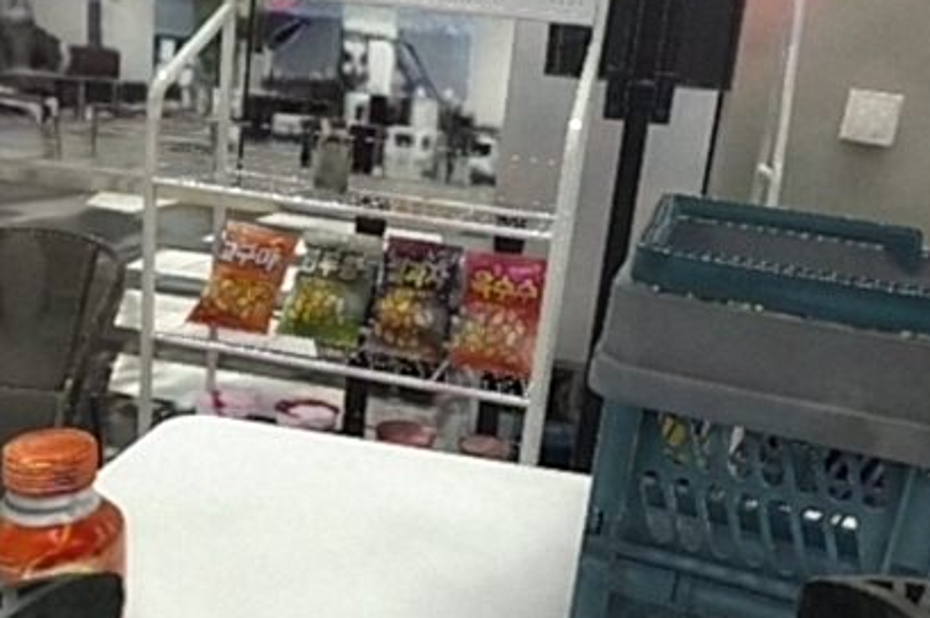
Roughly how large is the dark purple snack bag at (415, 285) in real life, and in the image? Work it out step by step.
Actual span ~ 23.0 cm
Edge pixels: (401, 356), (425, 240)
Span in the image = sqrt((425 - 401)**2 + (356 - 240)**2) = 118 px
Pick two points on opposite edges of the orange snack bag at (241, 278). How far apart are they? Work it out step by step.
Actual span ~ 13.5 cm
Edge pixels: (213, 269), (279, 292)
Span in the image = sqrt((279 - 213)**2 + (292 - 269)**2) = 70 px
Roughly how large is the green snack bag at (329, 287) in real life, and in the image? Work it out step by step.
Actual span ~ 22.0 cm
Edge pixels: (315, 340), (345, 231)
Span in the image = sqrt((345 - 315)**2 + (340 - 231)**2) = 113 px
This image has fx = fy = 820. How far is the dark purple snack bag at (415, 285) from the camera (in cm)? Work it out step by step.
Depth = focal length * actual span / span in the image = 820 * 23.0 / 118 = 159.8 cm
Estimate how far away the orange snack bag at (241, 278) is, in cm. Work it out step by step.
Depth = focal length * actual span / span in the image = 820 * 13.5 / 70 = 158.1 cm
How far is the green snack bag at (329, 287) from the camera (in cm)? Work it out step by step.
Depth = focal length * actual span / span in the image = 820 * 22.0 / 113 = 159.6 cm
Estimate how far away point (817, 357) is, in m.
0.318
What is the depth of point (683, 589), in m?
0.354
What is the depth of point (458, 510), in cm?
62.0
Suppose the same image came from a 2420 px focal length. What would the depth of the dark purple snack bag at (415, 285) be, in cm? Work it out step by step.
Depth = focal length * actual span / span in the image = 2420 * 23.0 / 118 = 471.7 cm
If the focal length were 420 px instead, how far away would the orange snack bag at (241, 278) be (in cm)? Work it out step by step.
Depth = focal length * actual span / span in the image = 420 * 13.5 / 70 = 81.0 cm
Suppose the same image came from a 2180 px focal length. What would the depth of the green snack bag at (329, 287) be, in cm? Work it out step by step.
Depth = focal length * actual span / span in the image = 2180 * 22.0 / 113 = 424.4 cm
